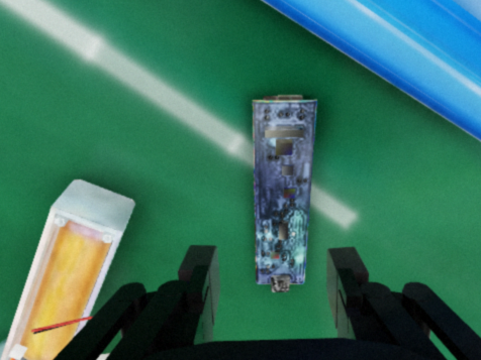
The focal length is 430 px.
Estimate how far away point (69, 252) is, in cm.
16.4
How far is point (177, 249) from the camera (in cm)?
19.7
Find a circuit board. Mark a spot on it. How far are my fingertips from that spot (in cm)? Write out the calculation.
Where the fingertips would meet: pixel (272, 268), depth ~ 13.5 cm
Circuit board: pixel (292, 185), depth ~ 17.3 cm
Ahead = object depth - fingertip depth = 17.3 - 13.5 = 3.8 cm
Right of the fingertips ~ 0.9 cm
Down from the fingertips ~ -2.7 cm
Distance = sqrt(ahead**2 + right**2 + down**2) = sqrt(3.8**2 + 0.9**2 + (-2.7)**2) = 4.7 cm
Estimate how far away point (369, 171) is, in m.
0.176
